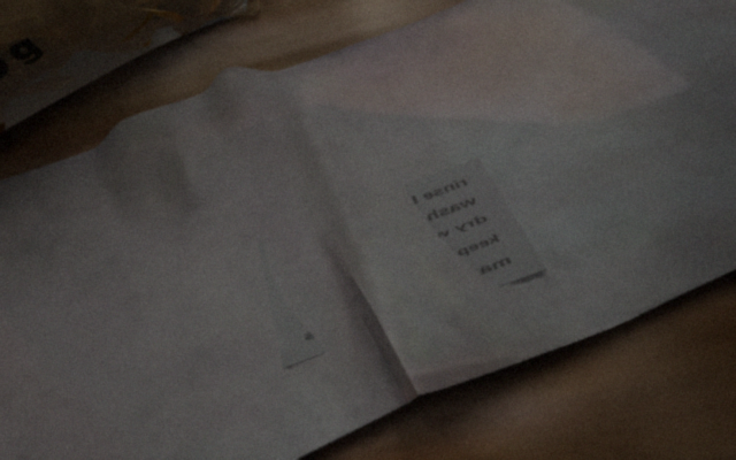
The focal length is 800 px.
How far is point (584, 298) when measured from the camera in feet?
0.554

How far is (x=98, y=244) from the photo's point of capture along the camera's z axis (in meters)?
0.221

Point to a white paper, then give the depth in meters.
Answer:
(484, 232), 0.187 meters

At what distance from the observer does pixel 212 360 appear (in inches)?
7.03

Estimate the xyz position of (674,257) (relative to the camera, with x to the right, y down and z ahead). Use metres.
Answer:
(0.066, 0.006, 0.172)

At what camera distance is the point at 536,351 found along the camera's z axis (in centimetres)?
15.8

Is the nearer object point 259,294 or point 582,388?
point 582,388

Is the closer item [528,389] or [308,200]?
[528,389]

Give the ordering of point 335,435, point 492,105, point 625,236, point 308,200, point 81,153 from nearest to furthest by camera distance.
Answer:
point 335,435 < point 625,236 < point 308,200 < point 492,105 < point 81,153

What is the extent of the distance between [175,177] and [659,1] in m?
0.158

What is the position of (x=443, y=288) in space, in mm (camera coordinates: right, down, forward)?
(17, 13, 175)

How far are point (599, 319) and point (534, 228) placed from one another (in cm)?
3.2

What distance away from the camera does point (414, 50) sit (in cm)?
25.1

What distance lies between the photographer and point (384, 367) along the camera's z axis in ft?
0.537

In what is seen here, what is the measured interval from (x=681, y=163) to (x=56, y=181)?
18.0cm

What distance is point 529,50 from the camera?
0.244 m

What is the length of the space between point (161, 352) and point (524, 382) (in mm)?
83

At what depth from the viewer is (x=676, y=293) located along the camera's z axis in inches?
6.49

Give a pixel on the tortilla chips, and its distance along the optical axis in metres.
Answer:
(129, 36), 0.279 metres
